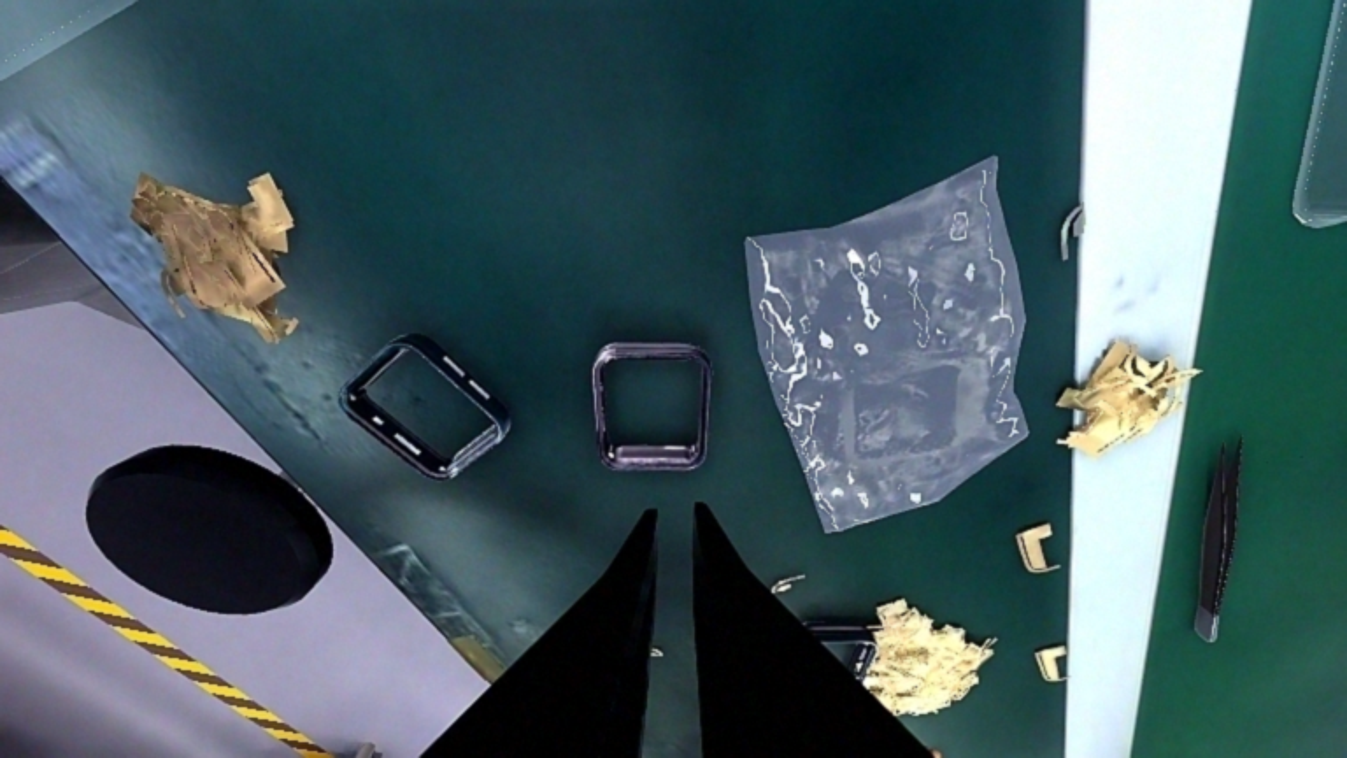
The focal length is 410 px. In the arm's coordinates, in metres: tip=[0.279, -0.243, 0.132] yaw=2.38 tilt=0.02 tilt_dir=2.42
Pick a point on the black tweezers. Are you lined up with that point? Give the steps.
Black tweezers: at (1221, 544)
Spot straight below the gripper: (673, 417)
Offset right in the image ≈ 0.245 m
Offset up in the image ≈ -0.060 m
Image right, in the arm's axes = (cos(yaw), sin(yaw)) = (cos(2.38), sin(2.38)) = (-0.724, 0.690)
Image up, in the arm's axes = (-sin(yaw), cos(yaw)) = (-0.690, -0.724)
Move = offset right * image right + offset up * image up = 0.245 * (-0.724, 0.690) + (-0.060) * (-0.690, -0.724) = (-0.136, 0.212) m
New position = tip + move = (0.279, -0.243) + (-0.136, 0.212) = (0.143, -0.031) m
Distance to move = sqrt((-0.136)^2 + 0.212^2) = 0.252 m
Lined up (within 0.02 m)? 0.252 >= 0.02, so no
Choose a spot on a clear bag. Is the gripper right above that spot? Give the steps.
Clear bag: at (932, 271)
Spot straight below the gripper: (673, 417)
Offset right in the image ≈ 0.086 m
Offset up in the image ≈ 0.058 m
Image right, in the arm's axes = (cos(yaw), sin(yaw)) = (cos(2.38), sin(2.38)) = (-0.724, 0.690)
Image up, in the arm's axes = (-sin(yaw), cos(yaw)) = (-0.690, -0.724)
Move = offset right * image right + offset up * image up = 0.086 * (-0.724, 0.690) + 0.058 * (-0.690, -0.724) = (-0.102, 0.017) m
New position = tip + move = (0.279, -0.243) + (-0.102, 0.017) = (0.177, -0.226) m
Distance to move = sqrt((-0.102)^2 + 0.017^2) = 0.103 m
Lined up (within 0.02 m)? 0.103 >= 0.02, so no
